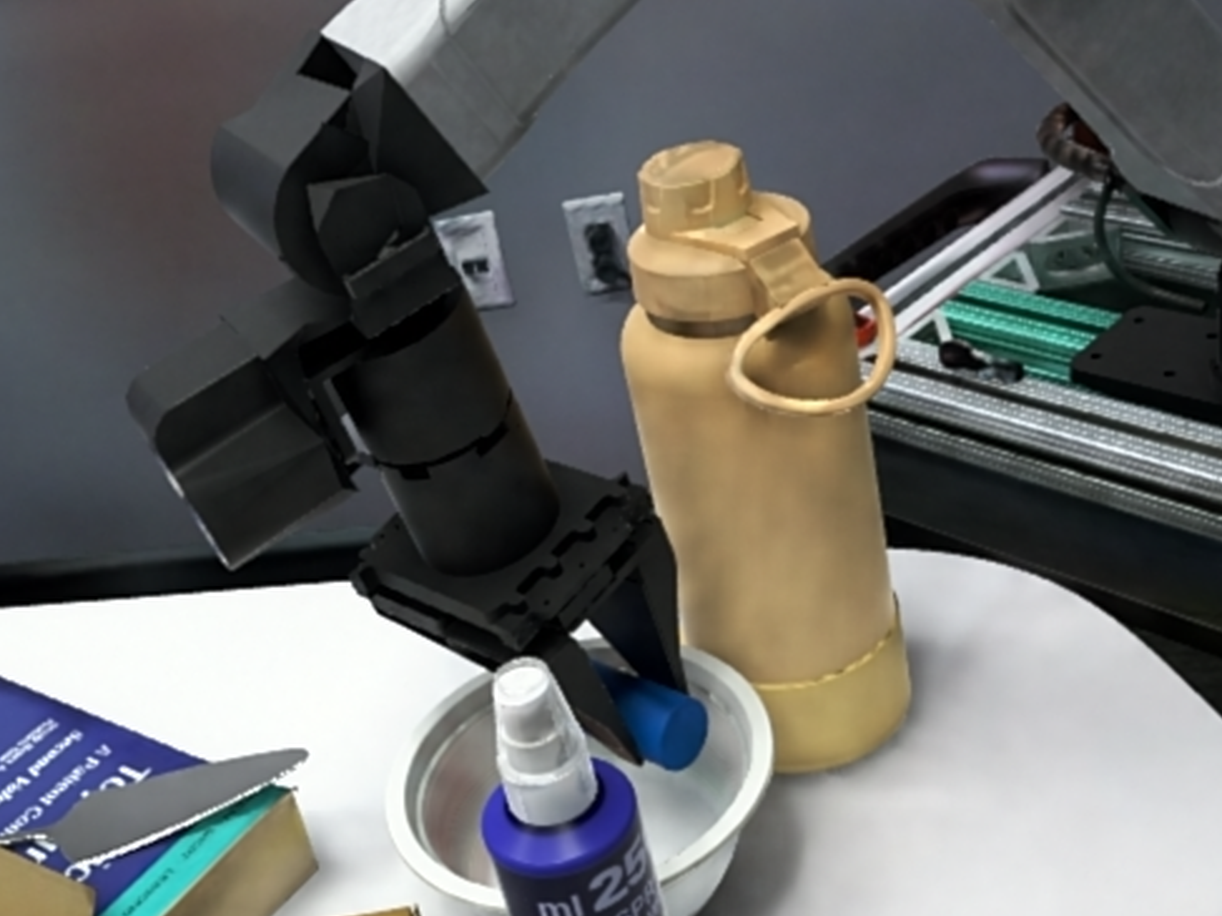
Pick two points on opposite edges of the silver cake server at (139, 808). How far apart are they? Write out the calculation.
Real size ≈ 11.4 cm
Opposite edges: (52, 841), (302, 747)
Size in the image = √((302 - 52)² + (841 - 747)²) = 267 px
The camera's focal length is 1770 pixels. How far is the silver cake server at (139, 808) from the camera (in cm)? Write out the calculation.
Depth = focal length × real size / size in the image = 1770 × 11.4 / 267 = 75.6 cm
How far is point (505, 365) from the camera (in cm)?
213.6
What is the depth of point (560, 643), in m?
0.642
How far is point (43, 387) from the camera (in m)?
2.263
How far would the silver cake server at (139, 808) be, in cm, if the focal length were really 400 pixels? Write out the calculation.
Depth = focal length × real size / size in the image = 400 × 11.4 / 267 = 17.1 cm
